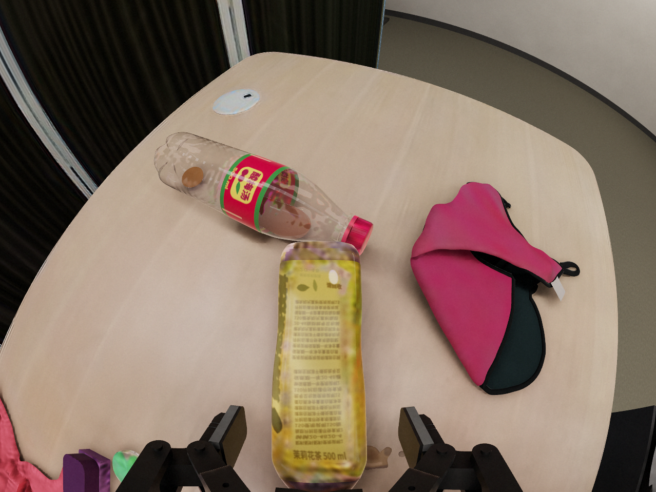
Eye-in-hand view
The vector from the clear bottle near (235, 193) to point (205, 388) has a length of 163 mm.
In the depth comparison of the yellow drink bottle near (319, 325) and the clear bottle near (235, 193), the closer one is the yellow drink bottle.
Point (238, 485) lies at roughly 70 mm from the camera.
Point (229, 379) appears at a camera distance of 204 mm.
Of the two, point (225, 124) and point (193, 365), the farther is point (225, 124).
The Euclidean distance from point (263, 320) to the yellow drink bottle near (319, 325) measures 76 mm.
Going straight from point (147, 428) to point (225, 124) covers 375 mm.
